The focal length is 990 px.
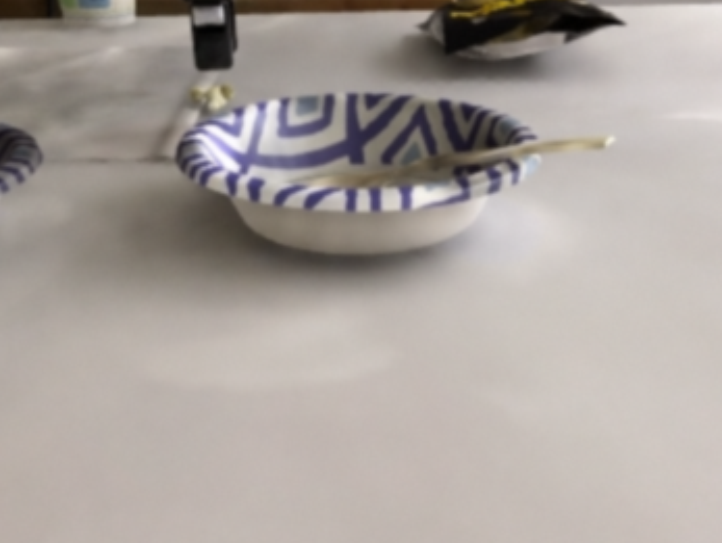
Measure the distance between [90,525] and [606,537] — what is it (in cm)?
12.4

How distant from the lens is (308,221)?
0.372m

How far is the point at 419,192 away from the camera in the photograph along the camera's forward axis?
1.151ft

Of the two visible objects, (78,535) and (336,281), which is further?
(336,281)

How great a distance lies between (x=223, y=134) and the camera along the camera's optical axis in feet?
1.425

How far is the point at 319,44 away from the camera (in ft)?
2.544

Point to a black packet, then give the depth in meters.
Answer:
(558, 21), 0.759 meters

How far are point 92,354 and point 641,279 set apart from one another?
0.198 meters

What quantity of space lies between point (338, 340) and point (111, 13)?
0.607 metres

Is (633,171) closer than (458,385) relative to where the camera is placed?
No

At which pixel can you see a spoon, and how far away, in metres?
(550, 144), 0.367 metres

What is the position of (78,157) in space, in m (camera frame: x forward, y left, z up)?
(0.508, 0.144, 0.058)

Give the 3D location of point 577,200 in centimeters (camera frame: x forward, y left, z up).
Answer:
(44.6, -9.7, 3.2)

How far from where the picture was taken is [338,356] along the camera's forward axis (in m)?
0.315

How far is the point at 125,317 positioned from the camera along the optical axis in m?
0.343

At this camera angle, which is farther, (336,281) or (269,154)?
(269,154)

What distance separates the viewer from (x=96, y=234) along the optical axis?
415 millimetres

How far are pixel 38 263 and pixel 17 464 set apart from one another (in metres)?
0.141

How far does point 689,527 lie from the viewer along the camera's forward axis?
9.26 inches
